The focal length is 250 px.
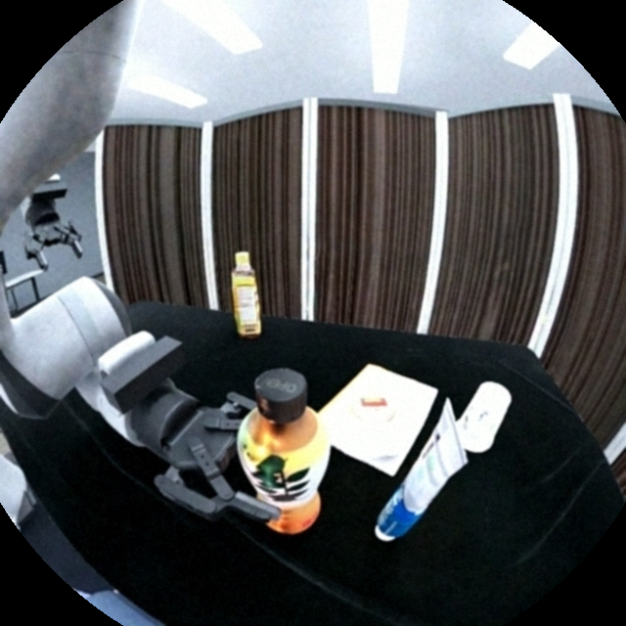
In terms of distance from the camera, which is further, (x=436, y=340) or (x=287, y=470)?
(x=436, y=340)

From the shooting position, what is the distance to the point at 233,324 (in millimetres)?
683

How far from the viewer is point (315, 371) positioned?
0.495m

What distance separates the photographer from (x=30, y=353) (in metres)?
0.116

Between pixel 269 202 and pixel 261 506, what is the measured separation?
0.989 metres

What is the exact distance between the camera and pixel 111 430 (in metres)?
0.297

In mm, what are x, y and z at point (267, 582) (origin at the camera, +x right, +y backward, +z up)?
(-45, -145, -269)

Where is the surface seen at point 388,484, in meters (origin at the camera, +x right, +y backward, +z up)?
(0.097, -0.261, -0.220)

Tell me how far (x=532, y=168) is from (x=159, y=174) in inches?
52.11

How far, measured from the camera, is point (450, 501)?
0.728ft

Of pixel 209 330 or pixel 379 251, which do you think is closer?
pixel 209 330

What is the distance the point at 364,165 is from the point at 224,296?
867mm

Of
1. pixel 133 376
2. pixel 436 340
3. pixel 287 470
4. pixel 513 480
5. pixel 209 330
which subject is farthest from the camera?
pixel 209 330

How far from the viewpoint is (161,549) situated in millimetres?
155

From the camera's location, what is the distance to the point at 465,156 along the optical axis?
0.670 metres

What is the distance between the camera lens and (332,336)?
62.5cm

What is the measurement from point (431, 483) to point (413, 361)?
42.1 centimetres
